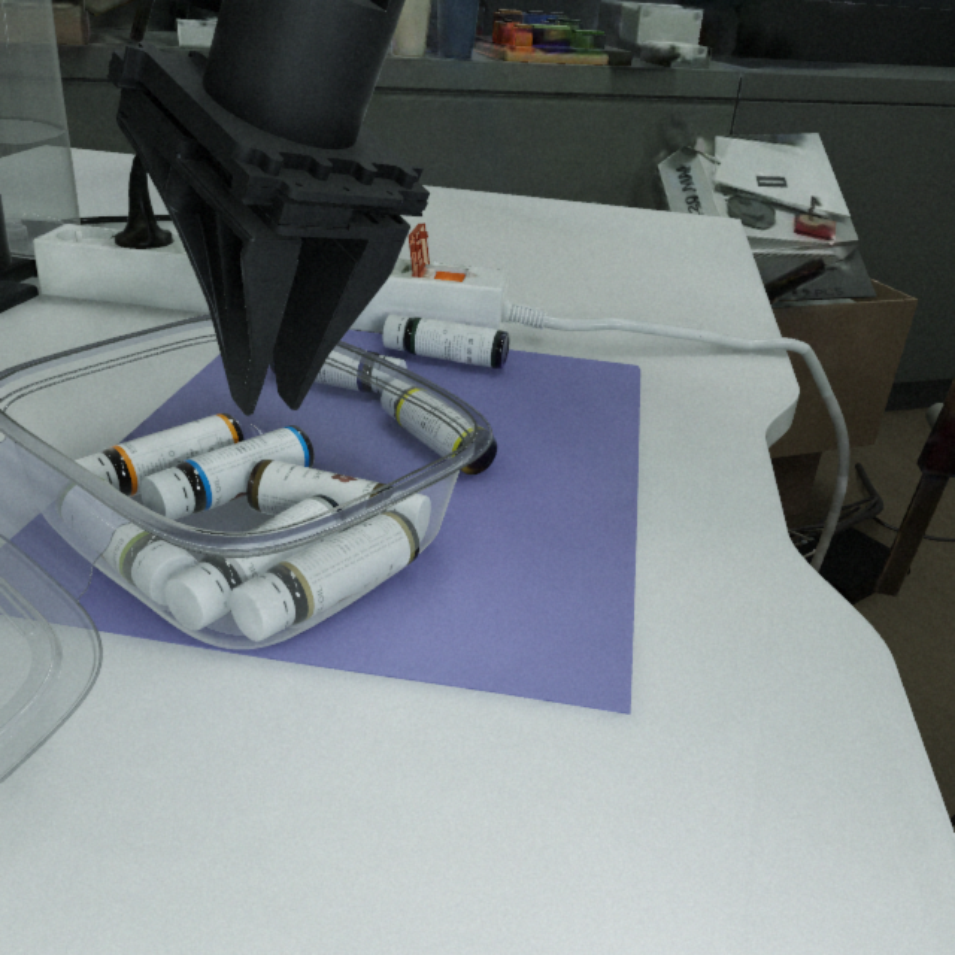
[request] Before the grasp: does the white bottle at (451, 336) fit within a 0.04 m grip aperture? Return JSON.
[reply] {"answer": true}
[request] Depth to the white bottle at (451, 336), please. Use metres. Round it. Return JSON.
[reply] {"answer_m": 0.58}
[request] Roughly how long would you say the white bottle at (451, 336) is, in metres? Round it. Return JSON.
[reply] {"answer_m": 0.07}
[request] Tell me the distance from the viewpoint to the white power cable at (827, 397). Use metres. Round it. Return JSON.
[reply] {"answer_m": 0.67}
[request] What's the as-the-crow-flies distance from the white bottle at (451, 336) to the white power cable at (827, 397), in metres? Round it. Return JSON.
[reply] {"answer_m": 0.28}
